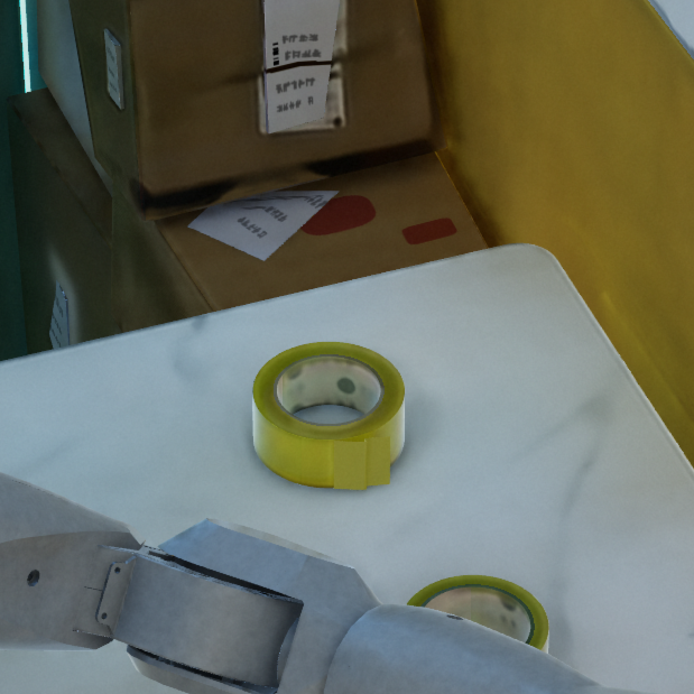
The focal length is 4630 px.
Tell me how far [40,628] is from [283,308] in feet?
2.41

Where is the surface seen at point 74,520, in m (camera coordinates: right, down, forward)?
(-0.166, 0.106, 2.819)

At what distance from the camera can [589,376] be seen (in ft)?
11.31

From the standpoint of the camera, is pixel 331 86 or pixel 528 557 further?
pixel 331 86

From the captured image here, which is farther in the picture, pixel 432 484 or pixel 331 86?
pixel 331 86

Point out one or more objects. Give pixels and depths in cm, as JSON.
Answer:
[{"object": "yellow tape roll", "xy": [376, 443], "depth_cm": 332.5}]

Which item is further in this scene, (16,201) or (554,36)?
(16,201)

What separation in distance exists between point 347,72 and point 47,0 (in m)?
0.43

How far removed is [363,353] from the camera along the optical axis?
3392mm

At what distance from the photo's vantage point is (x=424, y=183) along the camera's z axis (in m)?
3.90

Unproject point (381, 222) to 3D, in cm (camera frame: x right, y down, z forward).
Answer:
(2.9, -10.4, 386.4)

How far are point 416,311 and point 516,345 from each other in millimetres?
85

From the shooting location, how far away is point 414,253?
3.83 metres

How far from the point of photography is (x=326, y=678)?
2786 millimetres

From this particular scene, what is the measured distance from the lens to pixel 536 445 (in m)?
3.39

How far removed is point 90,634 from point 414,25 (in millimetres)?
1111

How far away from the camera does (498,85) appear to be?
3794 mm

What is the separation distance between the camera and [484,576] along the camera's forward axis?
320.8cm
